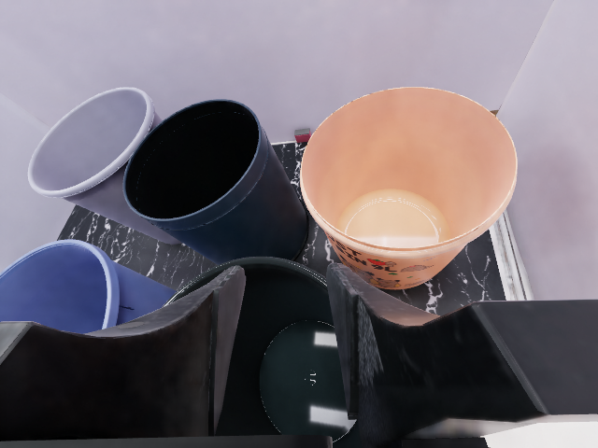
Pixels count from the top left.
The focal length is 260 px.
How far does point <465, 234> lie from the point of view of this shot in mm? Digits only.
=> 252
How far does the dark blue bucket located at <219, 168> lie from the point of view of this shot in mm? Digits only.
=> 562
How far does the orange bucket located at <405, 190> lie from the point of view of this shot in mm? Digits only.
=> 536
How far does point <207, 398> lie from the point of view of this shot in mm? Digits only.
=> 99
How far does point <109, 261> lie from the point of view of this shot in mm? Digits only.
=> 333
